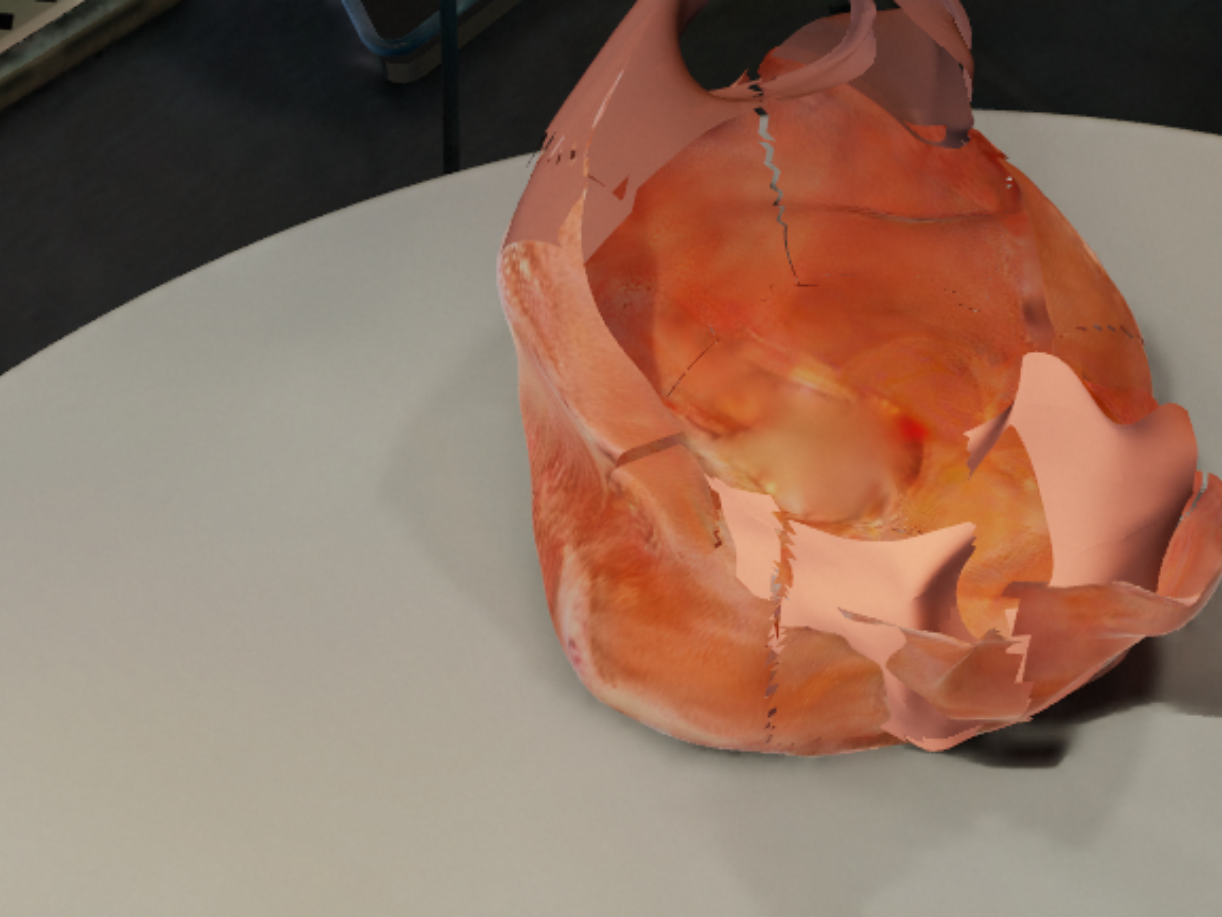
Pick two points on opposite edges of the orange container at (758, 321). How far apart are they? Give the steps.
Physical span ≈ 24.9 cm
Endpoints: (604, 43), (987, 731)
Apparent span = √((987 - 604)² + (731 - 43)²) = 787 px
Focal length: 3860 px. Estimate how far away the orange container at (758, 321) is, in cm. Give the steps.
Distance from the camera = focal length × physical span / apparent span = 3860 × 24.9 / 787 = 122.1 cm
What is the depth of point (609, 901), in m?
1.18
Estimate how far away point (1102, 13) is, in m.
2.88
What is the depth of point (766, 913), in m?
1.18
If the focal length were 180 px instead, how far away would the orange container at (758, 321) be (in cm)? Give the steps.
Distance from the camera = focal length × physical span / apparent span = 180 × 24.9 / 787 = 5.7 cm
